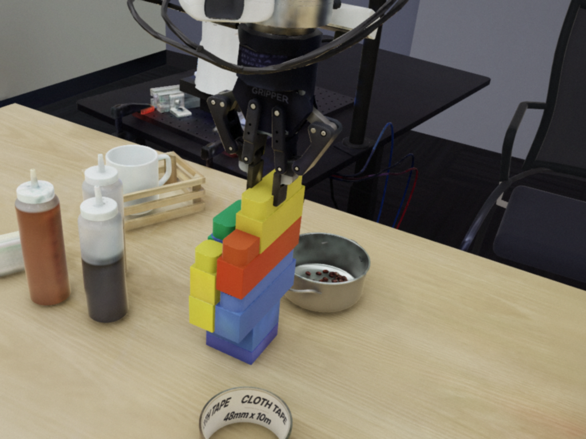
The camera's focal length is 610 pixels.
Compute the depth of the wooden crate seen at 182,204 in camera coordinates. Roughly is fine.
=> Approx. 99 cm.
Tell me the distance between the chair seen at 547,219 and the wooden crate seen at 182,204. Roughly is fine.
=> Approx. 113 cm.
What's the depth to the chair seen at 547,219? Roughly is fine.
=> Approx. 168 cm.
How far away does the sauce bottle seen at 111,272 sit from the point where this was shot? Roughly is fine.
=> Approx. 70 cm.
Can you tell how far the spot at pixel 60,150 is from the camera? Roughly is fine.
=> Approx. 113 cm.
